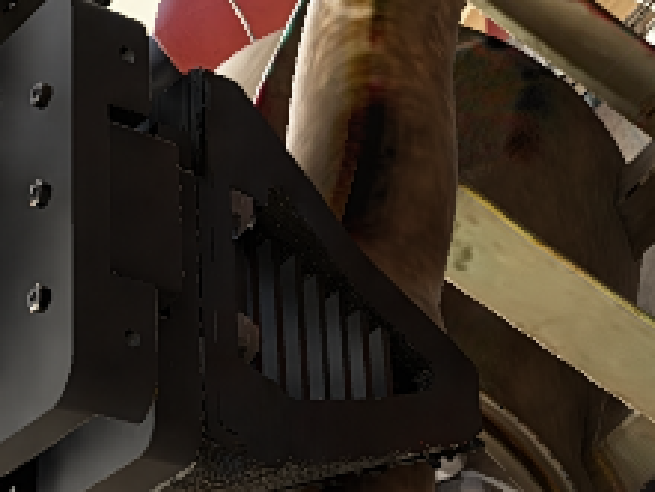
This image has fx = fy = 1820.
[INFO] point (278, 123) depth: 18.8 inches
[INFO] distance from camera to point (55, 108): 10.0 inches
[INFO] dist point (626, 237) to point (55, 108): 18.5 inches
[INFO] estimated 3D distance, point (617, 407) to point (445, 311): 2.5 inches
